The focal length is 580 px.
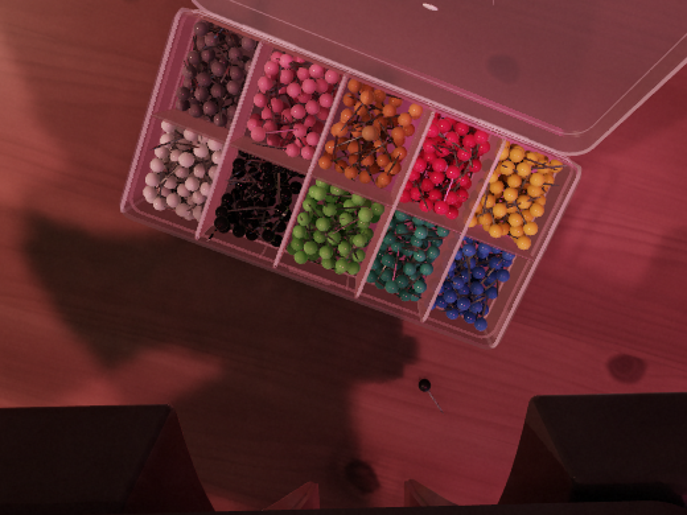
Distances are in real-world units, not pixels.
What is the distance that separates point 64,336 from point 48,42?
100mm

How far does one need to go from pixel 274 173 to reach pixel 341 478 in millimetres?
120

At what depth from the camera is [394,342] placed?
0.21 meters

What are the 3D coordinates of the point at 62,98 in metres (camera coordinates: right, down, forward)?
(-0.089, -0.052, 0.184)

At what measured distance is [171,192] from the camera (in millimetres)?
182

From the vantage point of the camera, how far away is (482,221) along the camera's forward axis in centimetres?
17.7

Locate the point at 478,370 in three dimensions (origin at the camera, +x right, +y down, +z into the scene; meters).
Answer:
(0.049, 0.039, 0.209)

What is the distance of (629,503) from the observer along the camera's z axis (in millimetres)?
39

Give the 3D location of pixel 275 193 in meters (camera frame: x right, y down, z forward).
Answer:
(-0.021, -0.021, 0.183)

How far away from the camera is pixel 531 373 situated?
20.8 cm

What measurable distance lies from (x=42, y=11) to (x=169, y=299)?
10.0 centimetres

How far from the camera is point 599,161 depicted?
18.1 cm

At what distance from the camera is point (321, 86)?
0.17 meters

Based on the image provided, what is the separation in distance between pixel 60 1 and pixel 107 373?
12.7cm

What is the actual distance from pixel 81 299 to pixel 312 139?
0.10m

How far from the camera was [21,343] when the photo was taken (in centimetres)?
21.4

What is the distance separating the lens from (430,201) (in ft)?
0.57
